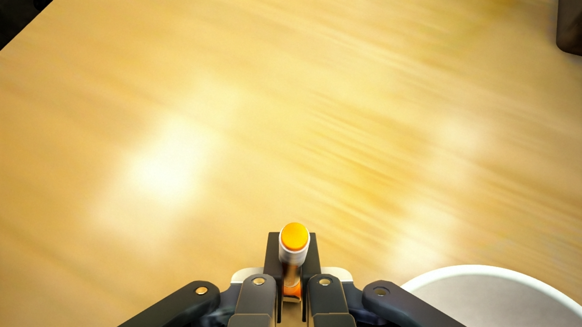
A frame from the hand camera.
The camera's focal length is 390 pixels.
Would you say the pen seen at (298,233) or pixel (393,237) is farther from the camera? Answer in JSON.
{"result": "pixel (393,237)"}

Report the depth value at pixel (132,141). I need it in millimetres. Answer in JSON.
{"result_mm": 281}

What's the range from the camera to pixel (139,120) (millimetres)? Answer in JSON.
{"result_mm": 289}

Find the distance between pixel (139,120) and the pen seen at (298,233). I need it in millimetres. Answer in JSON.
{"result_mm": 206}

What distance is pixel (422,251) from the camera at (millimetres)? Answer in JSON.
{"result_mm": 246}

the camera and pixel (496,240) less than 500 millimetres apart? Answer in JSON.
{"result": true}

